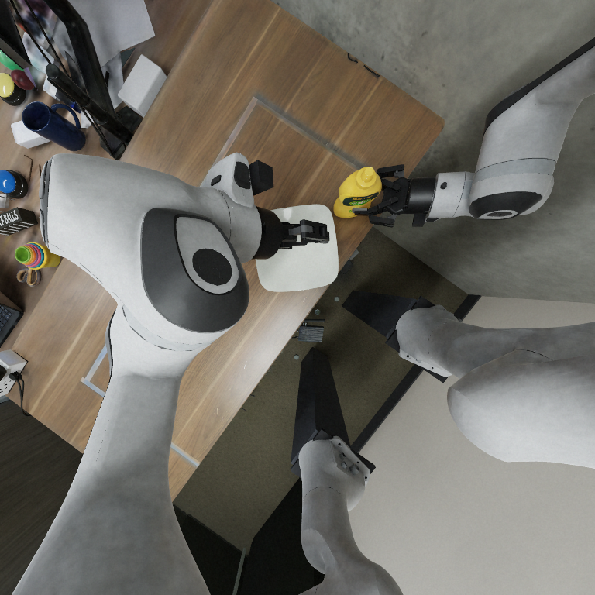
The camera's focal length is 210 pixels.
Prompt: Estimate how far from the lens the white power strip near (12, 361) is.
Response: 663 millimeters

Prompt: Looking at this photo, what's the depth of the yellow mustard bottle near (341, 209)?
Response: 546 millimeters

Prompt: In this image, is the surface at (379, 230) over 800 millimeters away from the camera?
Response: yes

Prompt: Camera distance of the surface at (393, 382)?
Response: 1497 millimeters

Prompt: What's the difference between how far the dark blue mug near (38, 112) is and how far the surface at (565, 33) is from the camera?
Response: 263 millimeters

